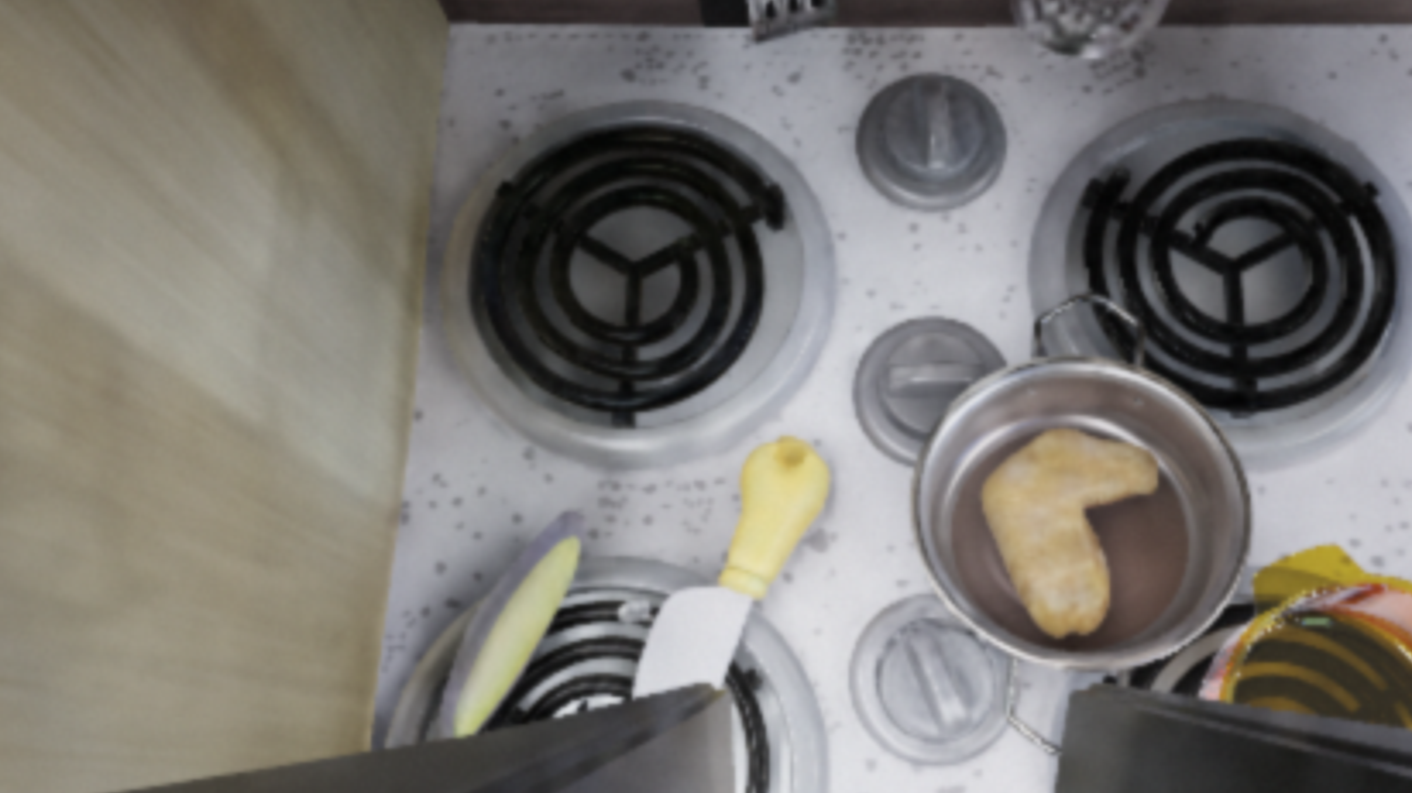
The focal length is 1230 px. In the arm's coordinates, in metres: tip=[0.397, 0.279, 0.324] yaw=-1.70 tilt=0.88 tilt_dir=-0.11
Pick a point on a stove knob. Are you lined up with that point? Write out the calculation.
Stove knob: at (943, 664)
Spot straight below the gripper: (854, 784)
Error right in the image: about 0.027 m
Error up in the image: about 0.034 m
Image right, in the arm's axes = (cos(yaw), sin(yaw)) = (cos(-1.70), sin(-1.70)) = (-0.129, -0.992)
Image up, in the arm's axes = (-sin(yaw), cos(yaw)) = (0.992, -0.129)
Move = error right * image right + error up * image up = 0.027 * (-0.129, -0.992) + 0.034 * (0.992, -0.129) = (0.030, -0.031) m
New position = tip + move = (0.397, 0.279) + (0.030, -0.031) = (0.427, 0.248) m
Length of the move = sqrt(0.030^2 + (-0.031)^2) = 0.043 m
Lined up (within 0.02 m)? 0.043 >= 0.02, so no
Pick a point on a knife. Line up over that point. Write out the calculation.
Knife: at (695, 643)
Spot straight below the gripper: (854, 784)
Error right in the image: about -0.048 m
Error up in the image: about 0.040 m
Image right, in the arm's axes = (cos(yaw), sin(yaw)) = (cos(-1.70), sin(-1.70)) = (-0.129, -0.992)
Image up, in the arm's axes = (-sin(yaw), cos(yaw)) = (0.992, -0.129)
Move = error right * image right + error up * image up = -0.048 * (-0.129, -0.992) + 0.040 * (0.992, -0.129) = (0.046, 0.042) m
New position = tip + move = (0.397, 0.279) + (0.046, 0.042) = (0.443, 0.321) m
Length of the move = sqrt(0.046^2 + 0.042^2) = 0.062 m
Lined up before moving (within 0.02 m)? 0.062 >= 0.02, so no
